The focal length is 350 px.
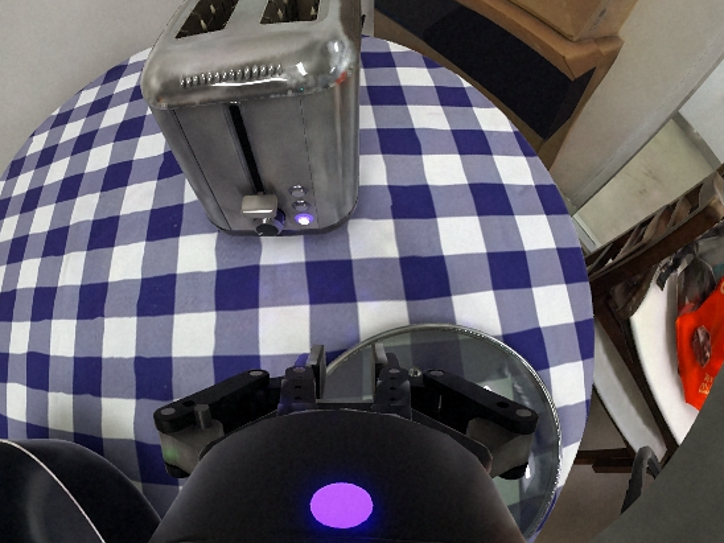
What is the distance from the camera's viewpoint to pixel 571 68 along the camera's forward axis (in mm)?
450

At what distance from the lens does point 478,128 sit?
1.263 feet

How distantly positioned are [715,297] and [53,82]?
1344 mm

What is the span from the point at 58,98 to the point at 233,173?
62.0cm

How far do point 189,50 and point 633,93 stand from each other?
105.9 cm

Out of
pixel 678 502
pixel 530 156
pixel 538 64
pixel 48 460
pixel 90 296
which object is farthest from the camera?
pixel 538 64

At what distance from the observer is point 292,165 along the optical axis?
22.9 centimetres

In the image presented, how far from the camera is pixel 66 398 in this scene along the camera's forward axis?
25.5 cm

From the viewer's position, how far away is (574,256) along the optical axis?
1.088 ft

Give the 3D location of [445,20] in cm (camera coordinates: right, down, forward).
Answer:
(17.4, -51.5, 57.5)

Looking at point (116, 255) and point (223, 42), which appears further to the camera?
point (116, 255)

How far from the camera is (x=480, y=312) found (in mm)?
307

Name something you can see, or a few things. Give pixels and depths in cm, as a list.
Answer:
- silver toaster [275, 120]: 19.1 cm

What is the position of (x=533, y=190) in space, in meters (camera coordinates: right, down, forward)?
(0.194, -0.093, 0.358)

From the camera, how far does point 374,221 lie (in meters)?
0.333

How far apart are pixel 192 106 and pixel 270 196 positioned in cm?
9.2

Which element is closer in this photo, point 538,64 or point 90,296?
point 90,296

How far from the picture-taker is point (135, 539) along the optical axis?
0.527ft
